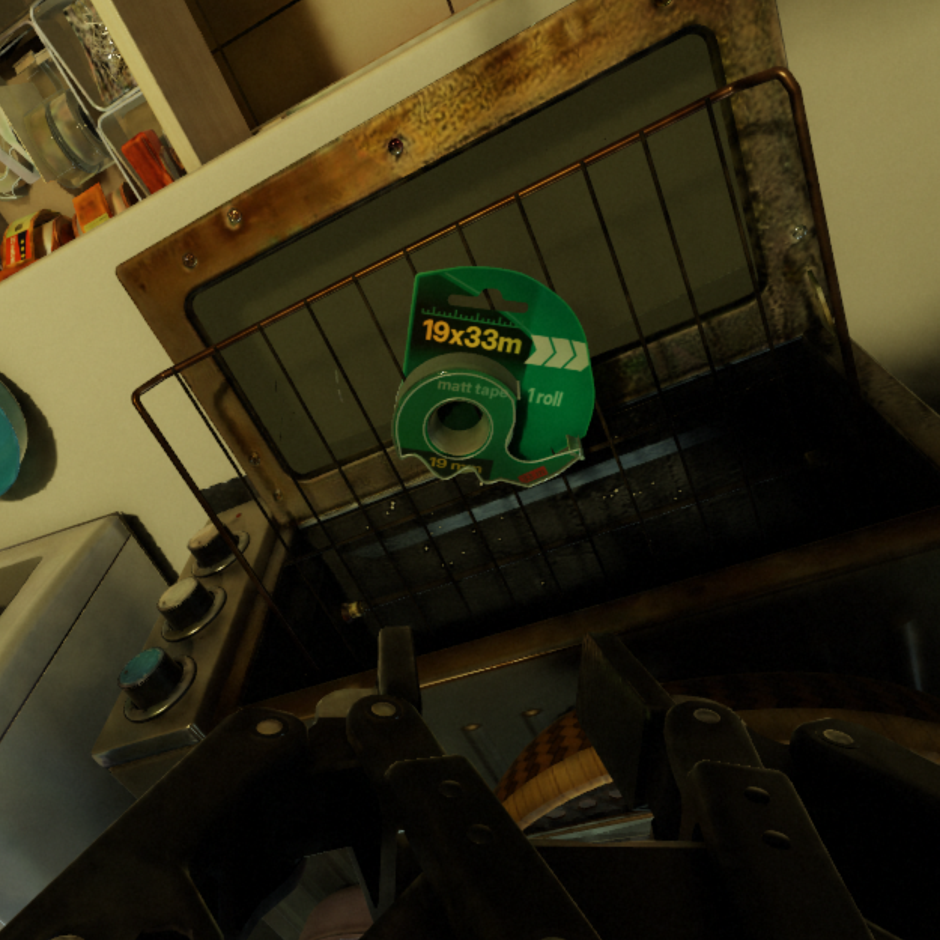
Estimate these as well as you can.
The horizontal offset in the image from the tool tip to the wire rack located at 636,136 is 3 inches right.
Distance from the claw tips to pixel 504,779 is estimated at 6 inches.
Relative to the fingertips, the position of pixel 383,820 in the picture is lower.
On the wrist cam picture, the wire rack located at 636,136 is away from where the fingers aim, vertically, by 6 inches up.
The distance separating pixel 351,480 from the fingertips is 13 inches.
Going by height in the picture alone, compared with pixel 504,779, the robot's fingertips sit higher.
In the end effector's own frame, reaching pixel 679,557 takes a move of 7 inches right, 3 inches down and 12 inches forward.
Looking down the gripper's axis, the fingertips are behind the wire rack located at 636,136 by 7 inches.
